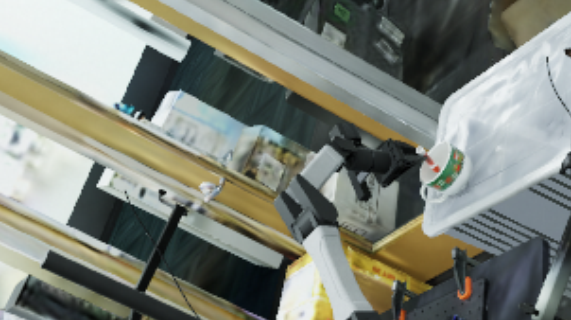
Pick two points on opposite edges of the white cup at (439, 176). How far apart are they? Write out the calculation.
True size ~ 14.8 cm
Edge pixels: (421, 195), (463, 153)
Apparent size = sqrt((463 - 421)**2 + (195 - 153)**2) = 59 px
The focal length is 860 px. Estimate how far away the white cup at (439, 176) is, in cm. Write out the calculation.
Depth = focal length * true size / apparent size = 860 * 14.8 / 59 = 215.7 cm
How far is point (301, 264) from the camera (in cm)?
316.5
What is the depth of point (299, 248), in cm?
325.1
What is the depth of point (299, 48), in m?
2.421
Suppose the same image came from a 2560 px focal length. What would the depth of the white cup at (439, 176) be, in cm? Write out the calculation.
Depth = focal length * true size / apparent size = 2560 * 14.8 / 59 = 642.2 cm
